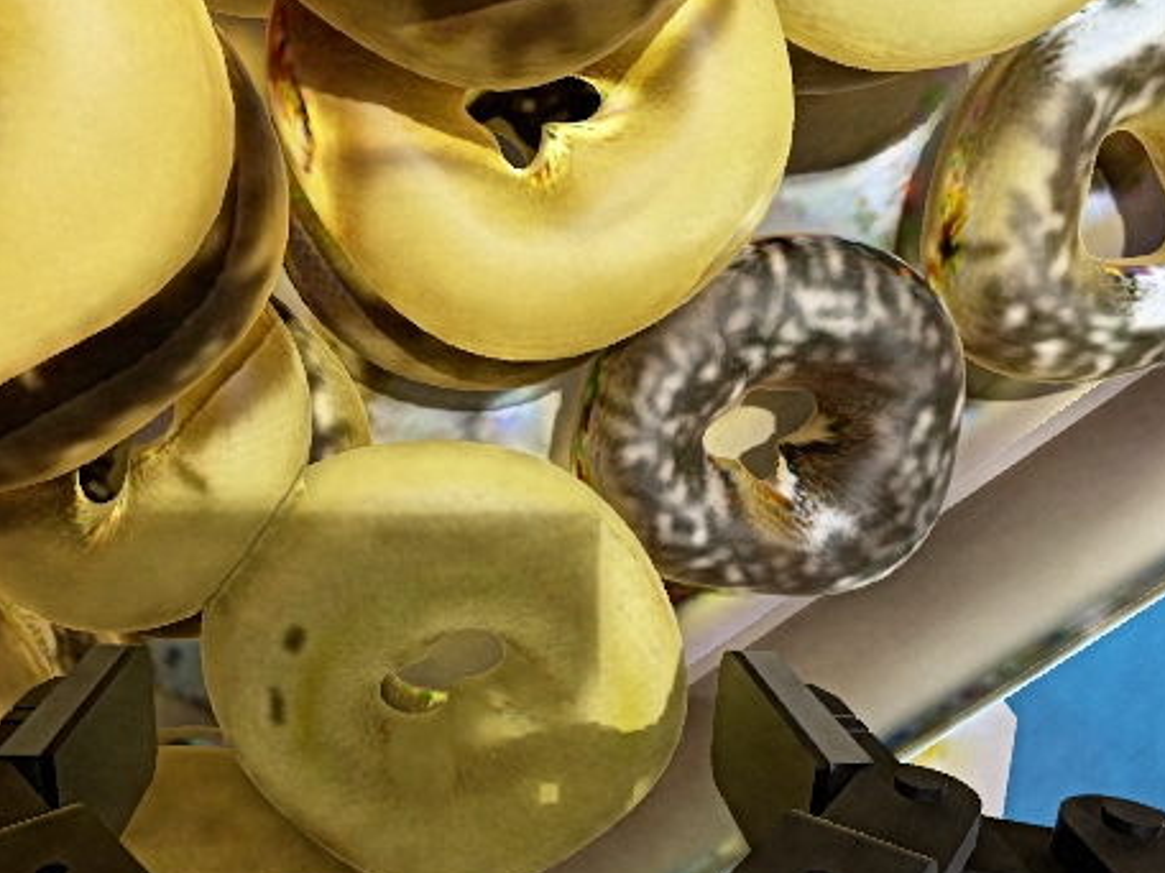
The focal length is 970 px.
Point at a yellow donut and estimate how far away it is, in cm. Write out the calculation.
Pixel: (568, 560)
Endpoints: (265, 528), (641, 800)
Span in pixels = √((641 - 265)² + (800 - 528)²) = 464 px
Actual span ≈ 7.7 cm
Distance from the camera = focal length · actual span / span in pixels = 970 · 7.7 / 464 = 16.1 cm
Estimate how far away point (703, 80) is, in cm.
13.5
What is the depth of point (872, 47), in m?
0.14
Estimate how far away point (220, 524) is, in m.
0.15
